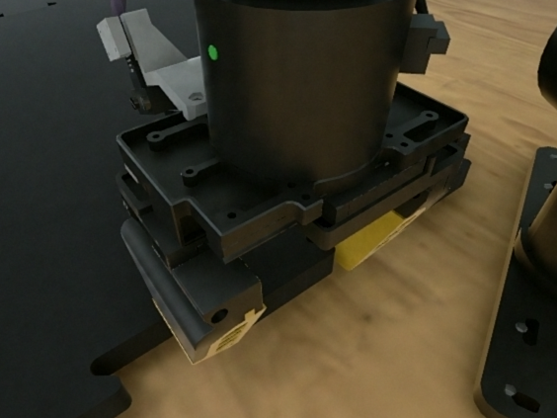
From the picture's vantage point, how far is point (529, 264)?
0.682ft

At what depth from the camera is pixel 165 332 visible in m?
0.187

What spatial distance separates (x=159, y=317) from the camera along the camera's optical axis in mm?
181

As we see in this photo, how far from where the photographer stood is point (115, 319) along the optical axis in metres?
0.180

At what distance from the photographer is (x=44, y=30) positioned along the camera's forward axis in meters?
0.418

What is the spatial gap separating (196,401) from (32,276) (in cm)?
10.4

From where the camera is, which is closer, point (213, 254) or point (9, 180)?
point (213, 254)

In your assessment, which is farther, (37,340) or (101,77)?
(101,77)

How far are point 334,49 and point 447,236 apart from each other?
0.641 ft

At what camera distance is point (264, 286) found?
193 millimetres

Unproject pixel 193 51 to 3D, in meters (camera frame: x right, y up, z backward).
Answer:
(-0.082, 0.150, -0.385)

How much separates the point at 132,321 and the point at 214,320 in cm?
7.9

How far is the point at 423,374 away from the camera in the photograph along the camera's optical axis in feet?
0.636

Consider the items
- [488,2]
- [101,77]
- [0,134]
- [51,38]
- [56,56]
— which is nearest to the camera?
[0,134]

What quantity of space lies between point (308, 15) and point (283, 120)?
0.025 meters

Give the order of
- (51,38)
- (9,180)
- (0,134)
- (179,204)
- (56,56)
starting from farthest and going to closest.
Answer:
(51,38) → (56,56) → (0,134) → (9,180) → (179,204)

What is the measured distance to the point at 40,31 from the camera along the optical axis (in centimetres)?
41.6

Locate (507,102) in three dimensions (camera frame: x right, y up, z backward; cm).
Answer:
(19.5, 9.1, -35.8)

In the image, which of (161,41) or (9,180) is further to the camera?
(9,180)

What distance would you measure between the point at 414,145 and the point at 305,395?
0.126 m

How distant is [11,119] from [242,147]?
274mm

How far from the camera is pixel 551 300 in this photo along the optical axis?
0.201 meters

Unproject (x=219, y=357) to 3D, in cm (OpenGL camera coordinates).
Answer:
(-3.0, -7.6, -20.2)
